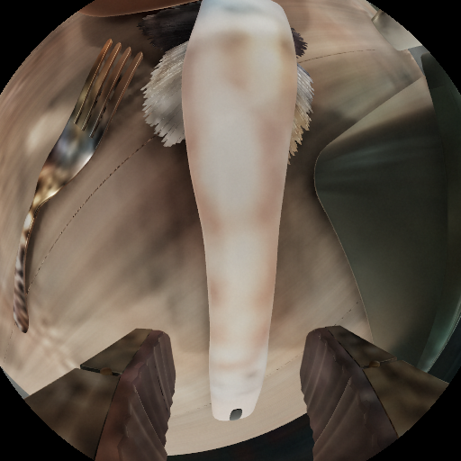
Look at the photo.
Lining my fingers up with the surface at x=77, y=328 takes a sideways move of 9.3 cm left.
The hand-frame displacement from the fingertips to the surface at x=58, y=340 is 12.1 cm left, 2.1 cm down and 0.6 cm forward.
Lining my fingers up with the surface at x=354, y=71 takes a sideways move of 8.4 cm right.
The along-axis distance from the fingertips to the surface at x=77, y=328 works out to 0.7 cm.
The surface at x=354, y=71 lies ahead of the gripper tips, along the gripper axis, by 0.5 cm.
